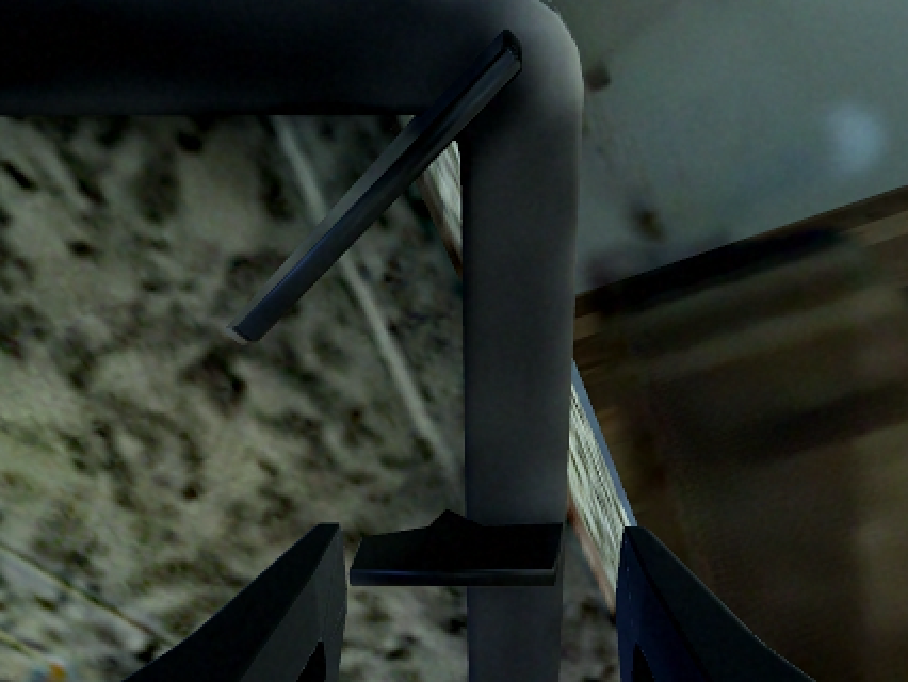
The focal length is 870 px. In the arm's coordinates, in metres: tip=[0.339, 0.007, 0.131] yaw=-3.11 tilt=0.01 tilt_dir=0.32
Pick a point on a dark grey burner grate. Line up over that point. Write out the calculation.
Dark grey burner grate: pixel (79, 50)
Where the gripper would land: (488, 420)
Gap right in the image ≈ -0.055 m
Gap up in the image ≈ 0.058 m
Image right, in the arm's axes = (cos(yaw), sin(yaw)) = (cos(-3.11), sin(-3.11)) = (-1.000, -0.032)
Image up, in the arm's axes = (-sin(yaw), cos(yaw)) = (0.032, -1.000)
Move = gap right × image right + gap up × image up = -0.055 × (-1.000, -0.032) + 0.058 × (0.032, -1.000) = (0.057, -0.056) m
Goal = tip + move = (0.339, 0.007) + (0.057, -0.056) = (0.396, -0.049) m
Length of the move = √(0.057² + (-0.056)²) = 0.080 m
Lined up to begin with (within 0.02 m)? 0.080 ≥ 0.02, so no
